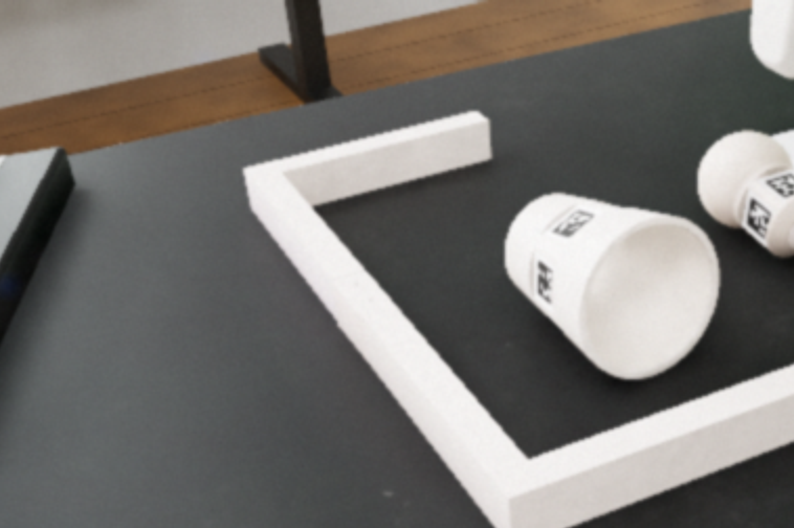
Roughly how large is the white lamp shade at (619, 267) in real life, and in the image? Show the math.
Real size ≈ 11.6 cm
Edges: (547, 195), (695, 343)
Size in pixels = √((695 − 547)² + (343 − 195)²) = 209 px
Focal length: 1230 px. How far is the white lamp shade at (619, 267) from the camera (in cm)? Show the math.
Depth = focal length × real size ÷ size in pixels = 1230 × 11.6 ÷ 209 = 68.3 cm
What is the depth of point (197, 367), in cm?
67.5
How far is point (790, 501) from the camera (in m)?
0.559
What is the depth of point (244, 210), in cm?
82.7
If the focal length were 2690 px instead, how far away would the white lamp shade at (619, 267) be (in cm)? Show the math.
Depth = focal length × real size ÷ size in pixels = 2690 × 11.6 ÷ 209 = 149.3 cm
